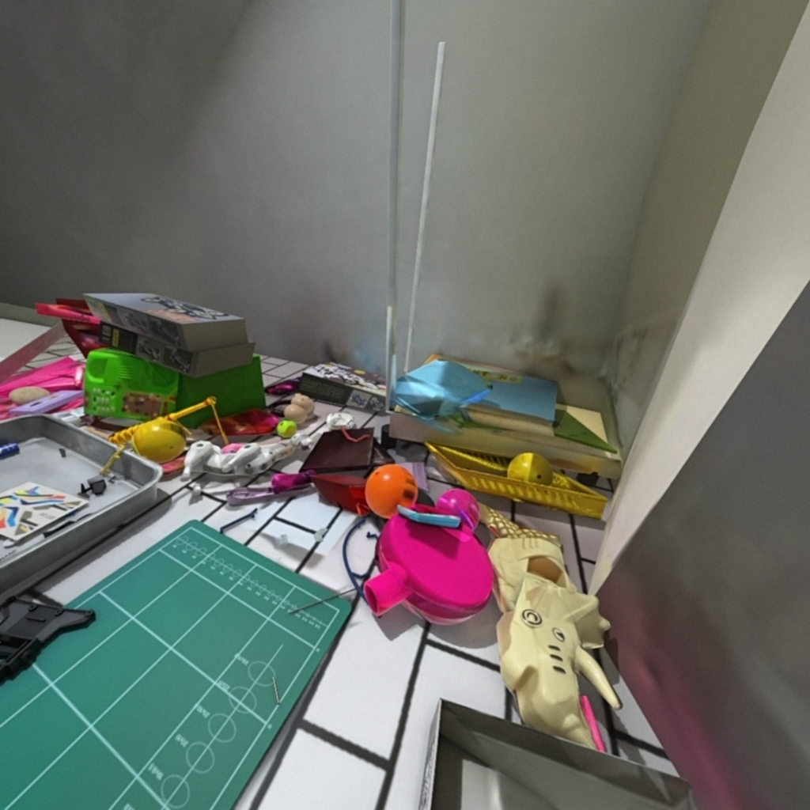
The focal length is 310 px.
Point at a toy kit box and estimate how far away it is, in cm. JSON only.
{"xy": [221, 335], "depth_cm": 47.7}
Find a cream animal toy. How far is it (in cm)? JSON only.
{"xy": [539, 646], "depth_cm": 22.0}
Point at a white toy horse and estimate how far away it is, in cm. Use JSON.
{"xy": [247, 463], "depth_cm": 41.6}
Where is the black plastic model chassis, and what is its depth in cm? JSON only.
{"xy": [17, 631], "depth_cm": 24.2}
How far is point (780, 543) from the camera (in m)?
0.164
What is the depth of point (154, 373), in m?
0.483
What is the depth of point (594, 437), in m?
0.488
